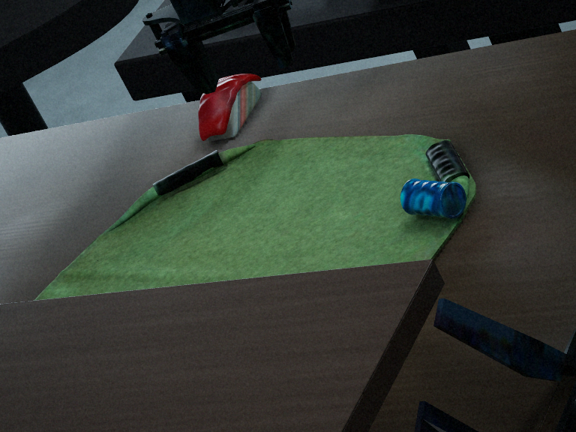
Input: Give me the range from the camera to the blue cylinder at [451, 202]. I need it in cm.
Output: 126 centimetres
Input: Give me the range from the camera to the spot at [217, 296]. I need it in cm.
Output: 105 centimetres
Input: Give me the range from the camera to the spot at [144, 85]. I need it in cm.
Output: 176 centimetres
Input: Give me the range from the camera to the spot at [126, 241]. I need it in cm.
Output: 143 centimetres
Input: Give me the range from the camera to the spot at [162, 19]. I need it in cm.
Output: 140 centimetres
Input: Give me the range from the camera to the spot at [186, 338]. I need it in cm.
Output: 103 centimetres
Input: What's the distance from my viewpoint to the spot at [519, 277]? I need it in cm.
Output: 119 centimetres
